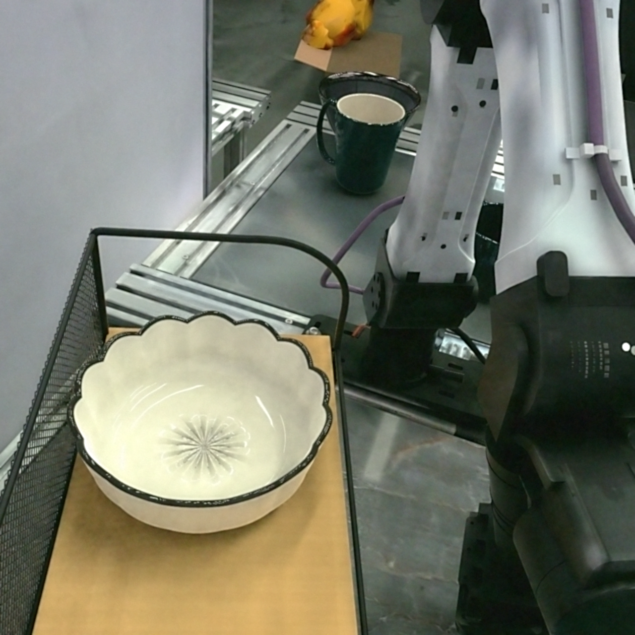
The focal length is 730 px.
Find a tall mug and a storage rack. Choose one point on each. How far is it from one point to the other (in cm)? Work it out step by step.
Tall mug: pixel (361, 120), depth ~ 97.4 cm
Storage rack: pixel (307, 585), depth ~ 36.7 cm
Gap in the image plane ~ 40.6 cm
Depth gap = 97.4 - 36.7 = 60.7 cm
Distance = sqrt(gap in the image plane**2 + depth gap**2) = sqrt(40.6**2 + 60.7**2) = 73.0 cm
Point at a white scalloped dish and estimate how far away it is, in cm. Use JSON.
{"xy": [195, 437], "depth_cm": 42.4}
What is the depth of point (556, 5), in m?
0.35
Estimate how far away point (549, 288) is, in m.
0.32
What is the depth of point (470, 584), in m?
0.44
